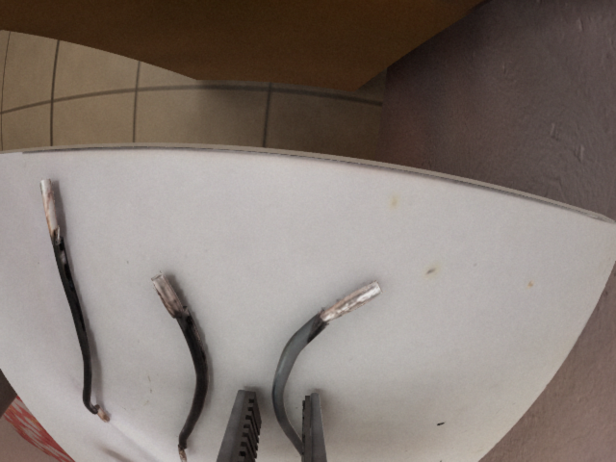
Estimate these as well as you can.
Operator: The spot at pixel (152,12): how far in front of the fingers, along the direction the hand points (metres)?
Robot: The spot at pixel (152,12) is 0.195 m ahead.
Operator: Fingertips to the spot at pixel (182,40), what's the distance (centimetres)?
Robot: It measures 43.8 cm.
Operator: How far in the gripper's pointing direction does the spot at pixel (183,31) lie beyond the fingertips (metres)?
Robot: 0.275 m or so.
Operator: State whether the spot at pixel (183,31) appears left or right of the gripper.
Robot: For the spot at pixel (183,31), it's left.
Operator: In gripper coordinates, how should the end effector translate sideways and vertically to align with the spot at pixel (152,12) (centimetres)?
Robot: Move the gripper 14.6 cm to the left and 24.5 cm up.
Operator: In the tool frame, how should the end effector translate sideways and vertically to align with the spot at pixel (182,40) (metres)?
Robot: The in-plane displacement from the gripper axis to the spot at pixel (182,40) amounts to 0.166 m to the left and 0.248 m up.
